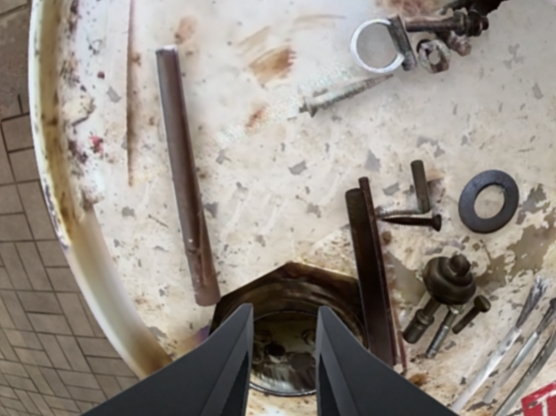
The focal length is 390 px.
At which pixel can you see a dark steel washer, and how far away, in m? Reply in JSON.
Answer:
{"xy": [507, 182], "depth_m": 0.145}

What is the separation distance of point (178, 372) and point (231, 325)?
0.090 feet

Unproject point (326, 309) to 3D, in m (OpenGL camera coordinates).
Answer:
(0.014, -0.029, -0.109)

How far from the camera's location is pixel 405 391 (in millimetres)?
61

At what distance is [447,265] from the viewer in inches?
5.92

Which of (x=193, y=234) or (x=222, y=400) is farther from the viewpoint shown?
(x=193, y=234)

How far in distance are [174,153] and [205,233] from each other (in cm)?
3.6

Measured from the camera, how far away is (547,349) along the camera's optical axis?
0.179m

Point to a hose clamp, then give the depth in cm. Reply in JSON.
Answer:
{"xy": [399, 29], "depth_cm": 11.9}

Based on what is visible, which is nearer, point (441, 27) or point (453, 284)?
point (441, 27)

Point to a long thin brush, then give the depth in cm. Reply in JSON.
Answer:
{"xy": [538, 365], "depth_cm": 18.3}

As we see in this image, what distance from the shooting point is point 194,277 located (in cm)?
16.1

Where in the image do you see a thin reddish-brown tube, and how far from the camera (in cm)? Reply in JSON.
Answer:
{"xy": [186, 184], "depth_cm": 14.6}

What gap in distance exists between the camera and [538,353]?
0.185 metres

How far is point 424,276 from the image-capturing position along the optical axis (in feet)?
0.503

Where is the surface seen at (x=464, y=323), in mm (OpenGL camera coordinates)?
(91, -57, -172)

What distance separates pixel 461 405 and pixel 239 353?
182 millimetres

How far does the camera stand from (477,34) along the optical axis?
0.390ft

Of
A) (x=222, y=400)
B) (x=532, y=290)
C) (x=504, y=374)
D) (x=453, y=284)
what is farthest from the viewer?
(x=504, y=374)

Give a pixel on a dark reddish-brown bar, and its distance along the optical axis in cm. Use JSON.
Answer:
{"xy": [375, 278], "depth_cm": 15.8}

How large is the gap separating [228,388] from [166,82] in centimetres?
10.4

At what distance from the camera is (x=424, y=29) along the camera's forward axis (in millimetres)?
122
